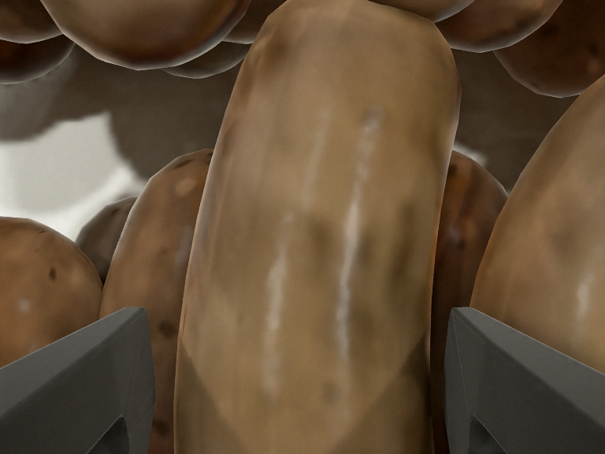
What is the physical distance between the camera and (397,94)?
0.085 meters

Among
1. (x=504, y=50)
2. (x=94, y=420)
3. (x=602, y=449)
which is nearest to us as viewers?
(x=602, y=449)

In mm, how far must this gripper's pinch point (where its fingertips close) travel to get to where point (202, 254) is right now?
18

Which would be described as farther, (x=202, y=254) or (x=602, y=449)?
(x=202, y=254)

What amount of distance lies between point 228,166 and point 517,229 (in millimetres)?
37

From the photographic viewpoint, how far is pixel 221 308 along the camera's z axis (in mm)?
82

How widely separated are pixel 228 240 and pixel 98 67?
9.4 cm

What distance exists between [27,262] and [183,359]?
1.40 inches

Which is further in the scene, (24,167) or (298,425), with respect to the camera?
(24,167)

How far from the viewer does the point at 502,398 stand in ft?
0.220

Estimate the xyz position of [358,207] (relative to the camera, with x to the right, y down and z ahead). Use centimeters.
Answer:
(0.7, -0.2, 8.2)

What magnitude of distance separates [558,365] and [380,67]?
0.136 feet

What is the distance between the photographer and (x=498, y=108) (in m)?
0.160

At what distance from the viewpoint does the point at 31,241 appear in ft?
0.359

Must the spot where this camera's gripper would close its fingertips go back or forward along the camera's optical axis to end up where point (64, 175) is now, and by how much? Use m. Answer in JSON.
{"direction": "forward", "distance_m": 0.067}

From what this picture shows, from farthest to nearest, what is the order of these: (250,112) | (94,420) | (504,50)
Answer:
(504,50), (250,112), (94,420)

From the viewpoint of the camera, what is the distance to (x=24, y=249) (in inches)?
4.25

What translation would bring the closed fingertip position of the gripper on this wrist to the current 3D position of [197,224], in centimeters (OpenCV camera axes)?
(-1.4, -1.7, 0.1)

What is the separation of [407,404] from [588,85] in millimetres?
89

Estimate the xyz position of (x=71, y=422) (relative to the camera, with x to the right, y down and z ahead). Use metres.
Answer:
(-0.021, 0.017, 0.062)

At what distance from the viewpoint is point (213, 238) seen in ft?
0.283

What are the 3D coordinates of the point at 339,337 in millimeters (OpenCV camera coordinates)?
(4, 13, 79)

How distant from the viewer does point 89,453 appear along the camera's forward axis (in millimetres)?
79

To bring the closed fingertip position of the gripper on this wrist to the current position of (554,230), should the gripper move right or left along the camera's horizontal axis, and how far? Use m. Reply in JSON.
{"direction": "right", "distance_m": 0.031}

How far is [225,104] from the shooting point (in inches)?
6.30
